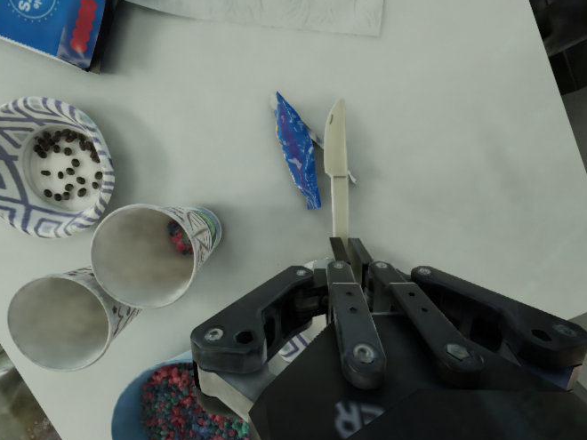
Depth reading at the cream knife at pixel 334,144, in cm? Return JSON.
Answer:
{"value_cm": 19}
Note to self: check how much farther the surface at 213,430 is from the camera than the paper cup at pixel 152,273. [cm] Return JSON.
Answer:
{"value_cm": 6}
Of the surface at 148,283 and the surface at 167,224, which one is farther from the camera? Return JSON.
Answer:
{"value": "surface at 167,224"}
